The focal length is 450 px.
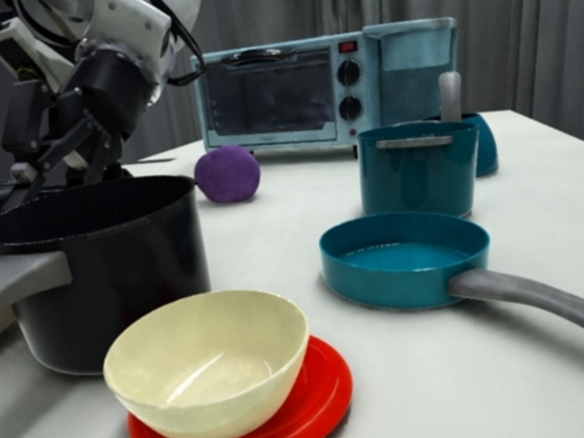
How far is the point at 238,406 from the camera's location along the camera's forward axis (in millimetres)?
147

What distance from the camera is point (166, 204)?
30.4 centimetres

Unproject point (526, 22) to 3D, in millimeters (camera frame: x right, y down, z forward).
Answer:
(925, -773, 1805)

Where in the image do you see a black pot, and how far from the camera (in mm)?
(110,268), 210 mm

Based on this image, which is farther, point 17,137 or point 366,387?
point 17,137

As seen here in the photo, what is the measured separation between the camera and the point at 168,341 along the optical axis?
0.207 metres

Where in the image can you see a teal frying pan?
(456, 261)

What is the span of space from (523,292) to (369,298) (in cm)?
8.4

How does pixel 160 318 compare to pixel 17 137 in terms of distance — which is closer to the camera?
pixel 160 318

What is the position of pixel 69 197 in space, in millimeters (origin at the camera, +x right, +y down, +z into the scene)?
(-146, -14, 294)

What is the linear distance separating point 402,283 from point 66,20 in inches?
17.67

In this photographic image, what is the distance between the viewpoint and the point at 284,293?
12.14 inches

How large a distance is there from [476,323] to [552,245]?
139 mm

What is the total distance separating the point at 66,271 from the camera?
8.02 inches

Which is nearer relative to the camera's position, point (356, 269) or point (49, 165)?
point (356, 269)

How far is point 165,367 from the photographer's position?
201mm

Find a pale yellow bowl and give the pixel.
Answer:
(215, 394)

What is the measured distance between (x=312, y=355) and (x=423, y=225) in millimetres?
180

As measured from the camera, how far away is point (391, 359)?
0.224 m

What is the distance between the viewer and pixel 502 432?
172 mm
